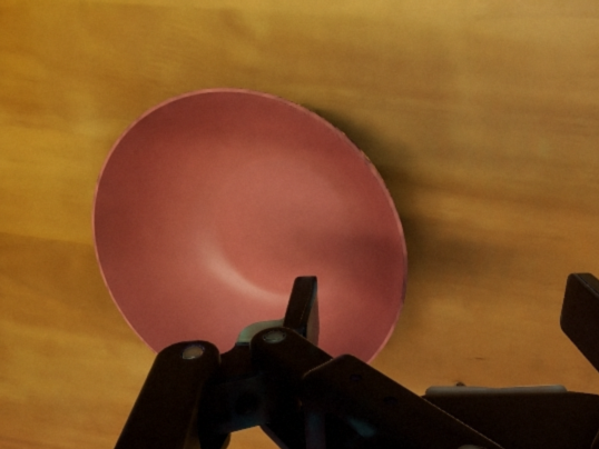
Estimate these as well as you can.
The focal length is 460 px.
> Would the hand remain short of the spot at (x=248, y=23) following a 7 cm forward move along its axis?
Yes
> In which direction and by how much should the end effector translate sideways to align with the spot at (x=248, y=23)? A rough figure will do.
The off-center distance of the spot at (x=248, y=23) from the gripper centerline is 9 cm left.
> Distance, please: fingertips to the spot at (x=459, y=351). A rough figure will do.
The gap between the jaw tips and the spot at (x=459, y=351) is about 15 cm.
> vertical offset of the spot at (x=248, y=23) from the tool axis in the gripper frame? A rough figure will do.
The up/down move of the end effector in its own frame that lines it up with the spot at (x=248, y=23) is 10 cm up.
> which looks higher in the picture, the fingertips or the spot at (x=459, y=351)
The fingertips are higher in the picture.
